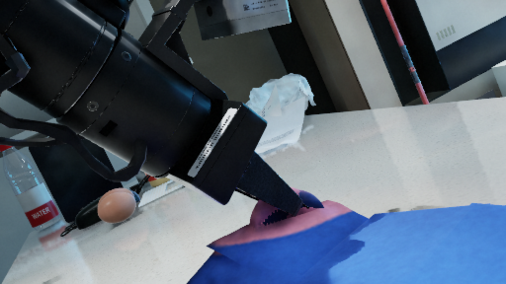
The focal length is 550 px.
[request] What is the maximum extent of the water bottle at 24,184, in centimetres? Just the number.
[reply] 19
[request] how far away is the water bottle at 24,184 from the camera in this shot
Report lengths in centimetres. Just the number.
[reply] 116
